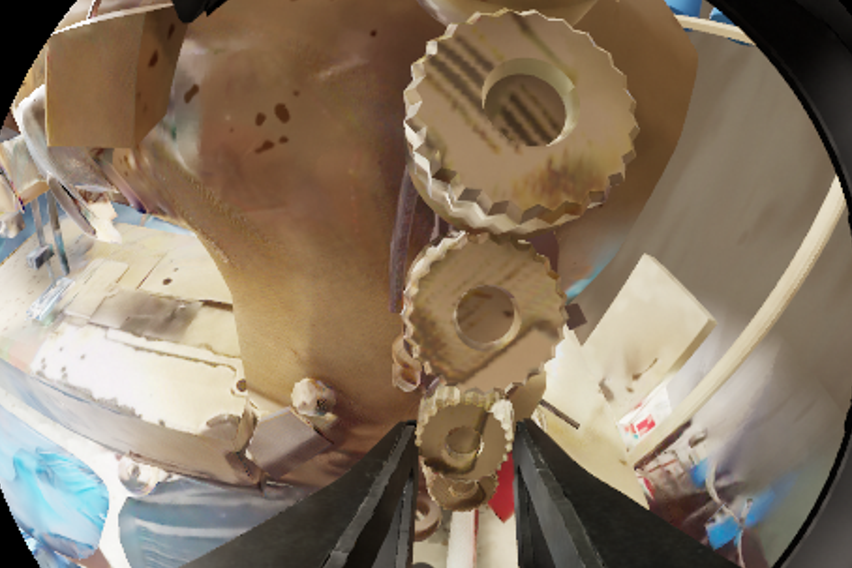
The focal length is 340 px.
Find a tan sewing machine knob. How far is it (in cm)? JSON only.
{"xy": [460, 435], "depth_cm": 8.5}
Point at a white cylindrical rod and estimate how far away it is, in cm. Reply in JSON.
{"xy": [458, 563], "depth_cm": 19.9}
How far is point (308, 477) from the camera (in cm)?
21.2
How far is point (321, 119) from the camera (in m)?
0.07
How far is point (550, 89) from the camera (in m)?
0.03
